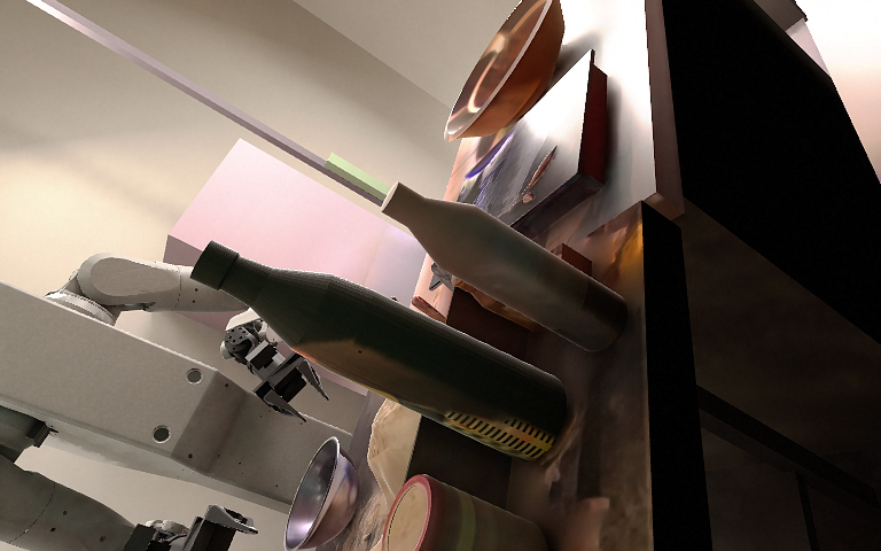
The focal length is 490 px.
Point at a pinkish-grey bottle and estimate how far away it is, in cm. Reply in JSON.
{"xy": [508, 266], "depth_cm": 39.6}
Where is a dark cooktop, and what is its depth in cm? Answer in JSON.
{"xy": [582, 137], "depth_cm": 64.4}
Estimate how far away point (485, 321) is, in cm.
54.7
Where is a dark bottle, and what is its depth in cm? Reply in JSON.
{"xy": [423, 371], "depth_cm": 39.6}
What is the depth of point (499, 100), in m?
0.940
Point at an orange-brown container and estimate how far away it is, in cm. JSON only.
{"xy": [480, 113], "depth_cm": 94.8}
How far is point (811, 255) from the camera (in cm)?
69.9
